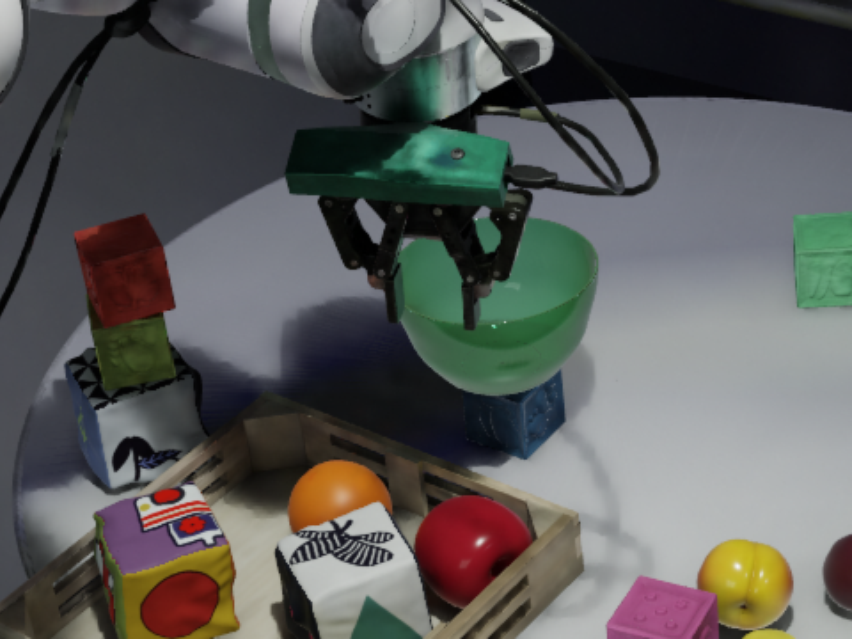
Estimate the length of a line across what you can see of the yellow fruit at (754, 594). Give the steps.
True size ≈ 6.0 cm
Edge pixels: (721, 543), (773, 622)
Size in pixels = √((773 − 721)² + (622 − 543)²) = 95 px
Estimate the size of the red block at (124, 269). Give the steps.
True size ≈ 7.5 cm
Edge pixels: (112, 222), (138, 319)
Size in pixels = √((138 − 112)² + (319 − 222)²) = 100 px
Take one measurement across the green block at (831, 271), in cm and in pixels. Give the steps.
True size ≈ 7.5 cm
Edge pixels: (828, 213), (833, 306)
Size in pixels = √((833 − 828)² + (306 − 213)²) = 93 px
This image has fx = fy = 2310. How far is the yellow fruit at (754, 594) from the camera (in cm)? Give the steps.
Distance from the camera = focal length × true size ÷ size in pixels = 2310 × 6.0 ÷ 95 = 145.9 cm
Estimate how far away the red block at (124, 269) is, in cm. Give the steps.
Distance from the camera = focal length × true size ÷ size in pixels = 2310 × 7.5 ÷ 100 = 173.2 cm
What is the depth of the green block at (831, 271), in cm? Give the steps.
Distance from the camera = focal length × true size ÷ size in pixels = 2310 × 7.5 ÷ 93 = 186.3 cm
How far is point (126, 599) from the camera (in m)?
1.53
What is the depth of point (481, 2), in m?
1.43
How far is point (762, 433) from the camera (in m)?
1.69
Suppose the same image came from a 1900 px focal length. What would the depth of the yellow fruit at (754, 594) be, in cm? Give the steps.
Distance from the camera = focal length × true size ÷ size in pixels = 1900 × 6.0 ÷ 95 = 120.0 cm
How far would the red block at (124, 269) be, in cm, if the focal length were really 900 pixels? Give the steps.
Distance from the camera = focal length × true size ÷ size in pixels = 900 × 7.5 ÷ 100 = 67.5 cm
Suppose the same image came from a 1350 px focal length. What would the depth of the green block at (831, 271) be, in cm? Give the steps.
Distance from the camera = focal length × true size ÷ size in pixels = 1350 × 7.5 ÷ 93 = 108.9 cm
